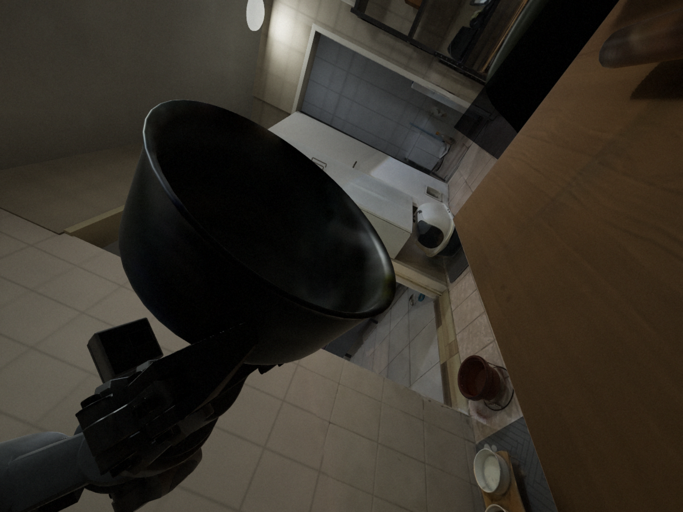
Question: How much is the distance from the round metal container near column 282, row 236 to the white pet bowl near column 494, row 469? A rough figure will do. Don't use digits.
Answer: One hundred twenty-three centimetres

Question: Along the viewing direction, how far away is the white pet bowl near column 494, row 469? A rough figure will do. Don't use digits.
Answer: Ninety-one centimetres

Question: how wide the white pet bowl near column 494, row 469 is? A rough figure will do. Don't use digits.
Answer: Thirteen centimetres

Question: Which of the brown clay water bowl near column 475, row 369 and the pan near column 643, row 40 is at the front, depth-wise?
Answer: The pan

